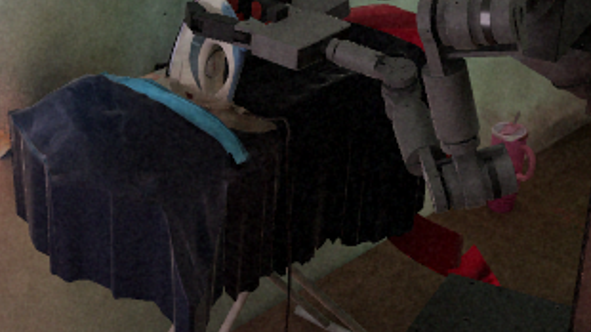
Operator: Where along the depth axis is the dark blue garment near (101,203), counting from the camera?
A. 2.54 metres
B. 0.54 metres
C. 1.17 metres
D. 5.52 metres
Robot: A
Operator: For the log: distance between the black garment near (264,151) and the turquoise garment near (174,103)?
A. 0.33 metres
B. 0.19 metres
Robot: B
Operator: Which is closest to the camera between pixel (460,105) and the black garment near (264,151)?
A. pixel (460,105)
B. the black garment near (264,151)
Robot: A
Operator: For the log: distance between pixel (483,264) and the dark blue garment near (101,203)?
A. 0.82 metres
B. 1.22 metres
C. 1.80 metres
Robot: B
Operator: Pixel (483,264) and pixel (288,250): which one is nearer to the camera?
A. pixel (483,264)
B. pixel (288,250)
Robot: B
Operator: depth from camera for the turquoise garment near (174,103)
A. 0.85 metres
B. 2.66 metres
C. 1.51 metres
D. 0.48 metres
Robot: B
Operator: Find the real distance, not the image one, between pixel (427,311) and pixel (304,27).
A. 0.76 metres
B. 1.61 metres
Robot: A
